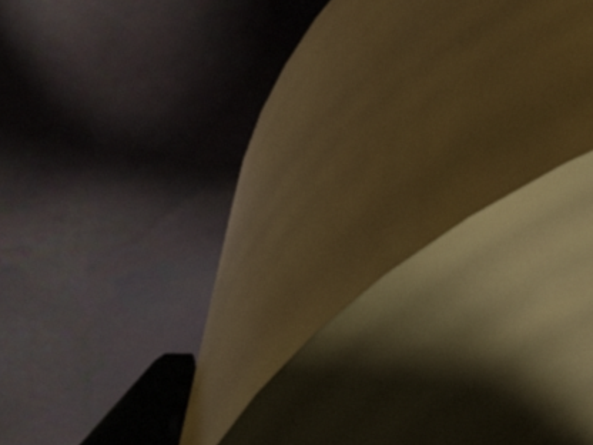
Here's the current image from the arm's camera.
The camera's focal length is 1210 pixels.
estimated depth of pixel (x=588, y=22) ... 6.7cm
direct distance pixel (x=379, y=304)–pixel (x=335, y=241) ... 0.8cm
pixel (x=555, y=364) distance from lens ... 6.5cm
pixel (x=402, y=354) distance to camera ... 6.5cm
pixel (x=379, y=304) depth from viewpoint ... 6.3cm
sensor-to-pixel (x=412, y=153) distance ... 6.9cm
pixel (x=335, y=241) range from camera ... 7.0cm
